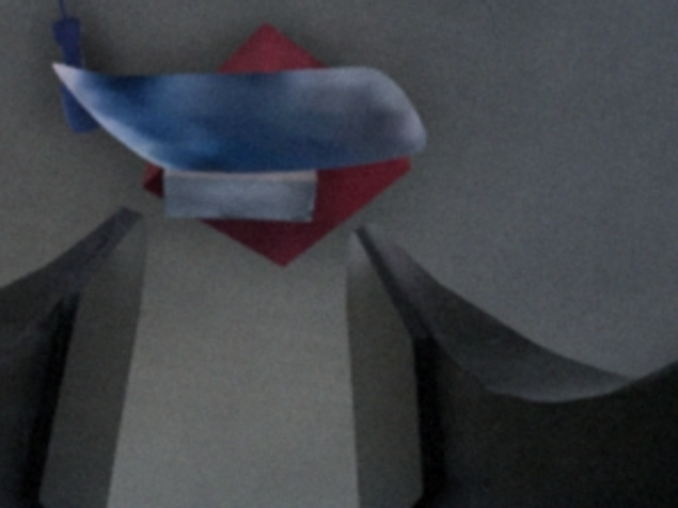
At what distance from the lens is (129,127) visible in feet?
0.430

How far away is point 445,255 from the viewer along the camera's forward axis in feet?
0.659

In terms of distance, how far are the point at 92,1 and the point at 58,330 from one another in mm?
76

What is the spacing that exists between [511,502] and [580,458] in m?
0.015

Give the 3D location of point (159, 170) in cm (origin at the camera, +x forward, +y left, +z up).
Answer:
(14.8, 3.7, 1.7)

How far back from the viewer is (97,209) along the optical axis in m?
0.178

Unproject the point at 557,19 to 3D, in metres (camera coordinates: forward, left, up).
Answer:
(0.149, -0.048, 0.048)

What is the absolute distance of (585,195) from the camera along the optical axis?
0.621 feet

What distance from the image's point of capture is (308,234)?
0.165 m

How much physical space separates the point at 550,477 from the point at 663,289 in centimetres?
18.9

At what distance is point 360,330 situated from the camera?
0.134 meters

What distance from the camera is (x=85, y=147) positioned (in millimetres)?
163

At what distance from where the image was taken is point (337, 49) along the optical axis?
150 millimetres
